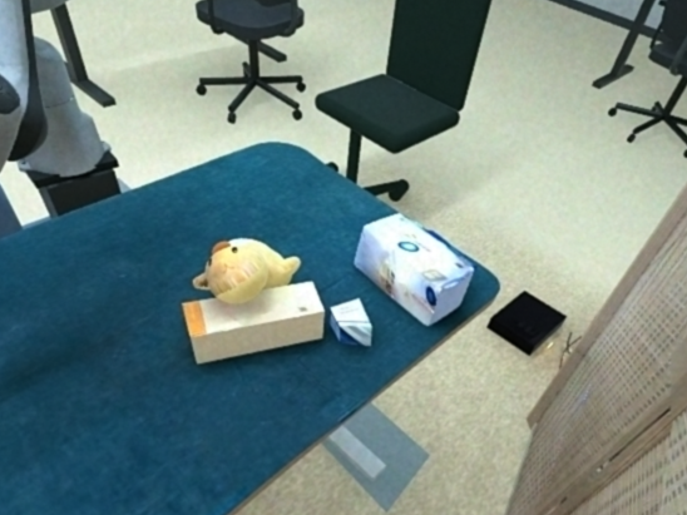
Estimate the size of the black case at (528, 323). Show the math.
True size ≈ 20.4 cm
Endpoints: (504, 306), (548, 337)
Apparent size = √((548 − 504)² + (337 − 306)²) = 54 px
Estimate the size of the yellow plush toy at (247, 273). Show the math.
True size ≈ 12.1 cm
Endpoints: (209, 258), (278, 286)
Apparent size = √((278 − 209)² + (286 − 258)²) = 74 px
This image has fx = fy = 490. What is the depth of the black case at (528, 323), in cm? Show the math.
Depth = focal length × true size / apparent size = 490 × 20.4 / 54 = 185.1 cm
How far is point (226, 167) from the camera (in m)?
1.15
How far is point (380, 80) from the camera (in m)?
2.13
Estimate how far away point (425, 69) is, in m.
2.04
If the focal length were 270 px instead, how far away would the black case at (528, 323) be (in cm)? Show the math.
Depth = focal length × true size / apparent size = 270 × 20.4 / 54 = 102.0 cm
